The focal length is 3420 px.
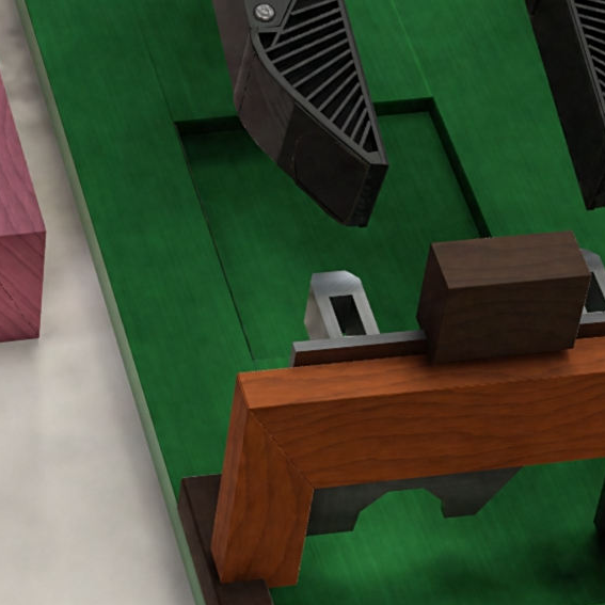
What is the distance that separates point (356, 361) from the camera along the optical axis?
780 mm

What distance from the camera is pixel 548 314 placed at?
77.5cm

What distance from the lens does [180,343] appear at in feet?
2.892

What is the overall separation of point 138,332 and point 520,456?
0.420 ft

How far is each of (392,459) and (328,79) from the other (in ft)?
0.291

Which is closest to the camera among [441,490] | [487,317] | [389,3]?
[487,317]

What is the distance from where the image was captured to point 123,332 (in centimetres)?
88.5

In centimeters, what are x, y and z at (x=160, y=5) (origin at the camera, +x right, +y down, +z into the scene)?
(-4.1, -8.5, 97.7)

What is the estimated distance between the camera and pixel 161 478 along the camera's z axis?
85.7 cm

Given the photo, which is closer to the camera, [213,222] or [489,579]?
[489,579]

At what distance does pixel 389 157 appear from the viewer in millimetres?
948

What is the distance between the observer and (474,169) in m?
0.940

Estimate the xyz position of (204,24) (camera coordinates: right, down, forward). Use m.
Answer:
(-0.028, -0.079, 0.973)

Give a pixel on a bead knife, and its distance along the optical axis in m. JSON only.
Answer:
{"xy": [499, 311], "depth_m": 0.770}

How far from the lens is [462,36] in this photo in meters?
0.980

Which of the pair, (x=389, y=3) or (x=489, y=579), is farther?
(x=389, y=3)

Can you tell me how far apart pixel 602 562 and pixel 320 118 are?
14.0cm

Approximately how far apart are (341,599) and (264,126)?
0.384ft
